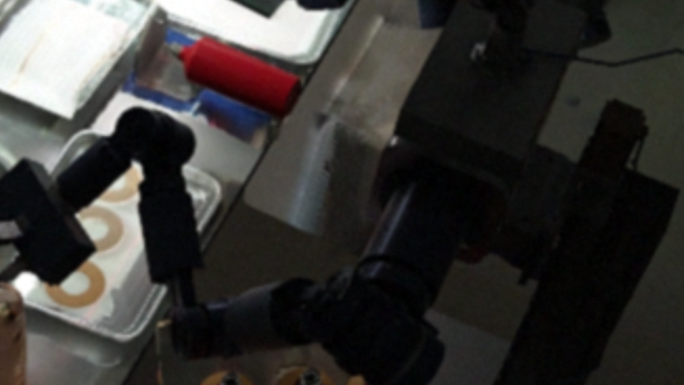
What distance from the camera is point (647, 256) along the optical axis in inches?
81.93

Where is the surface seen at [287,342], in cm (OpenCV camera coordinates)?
(-6.4, 17.7, 186.6)

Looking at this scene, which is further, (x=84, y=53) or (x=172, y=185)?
(x=84, y=53)

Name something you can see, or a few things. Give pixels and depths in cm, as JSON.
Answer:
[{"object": "white sheet", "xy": [38, 72], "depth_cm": 248.9}, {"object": "red bottle", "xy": [212, 65], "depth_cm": 249.3}]

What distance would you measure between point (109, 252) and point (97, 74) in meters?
0.315

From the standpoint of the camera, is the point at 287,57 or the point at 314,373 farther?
the point at 287,57

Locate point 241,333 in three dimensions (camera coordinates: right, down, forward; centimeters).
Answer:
(-12.3, 17.4, 194.6)

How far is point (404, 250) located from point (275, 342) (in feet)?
0.645

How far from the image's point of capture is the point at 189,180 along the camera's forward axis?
2.446 m

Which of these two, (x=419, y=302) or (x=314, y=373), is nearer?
(x=419, y=302)

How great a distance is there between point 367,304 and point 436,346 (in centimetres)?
9.7

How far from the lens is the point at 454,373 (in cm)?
279.1

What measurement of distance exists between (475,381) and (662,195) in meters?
0.812

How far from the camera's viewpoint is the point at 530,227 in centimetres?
208.7

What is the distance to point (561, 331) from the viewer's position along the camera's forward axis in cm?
226.6

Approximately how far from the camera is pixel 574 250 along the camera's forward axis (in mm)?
2083

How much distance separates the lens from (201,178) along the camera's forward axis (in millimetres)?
2441

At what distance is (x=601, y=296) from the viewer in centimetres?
217.6
